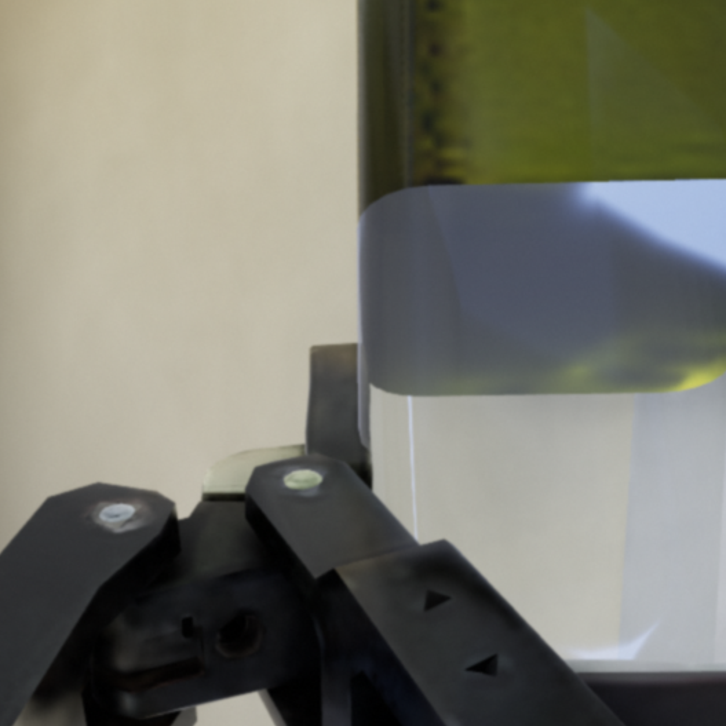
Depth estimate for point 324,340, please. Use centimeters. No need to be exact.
~29 centimeters.
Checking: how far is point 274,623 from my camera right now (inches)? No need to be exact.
~5 inches.
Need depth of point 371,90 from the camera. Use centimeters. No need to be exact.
~16 centimeters.
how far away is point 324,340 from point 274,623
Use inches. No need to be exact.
~7 inches.
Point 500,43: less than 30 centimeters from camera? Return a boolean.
True
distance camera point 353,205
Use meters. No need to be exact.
~0.29 meters.
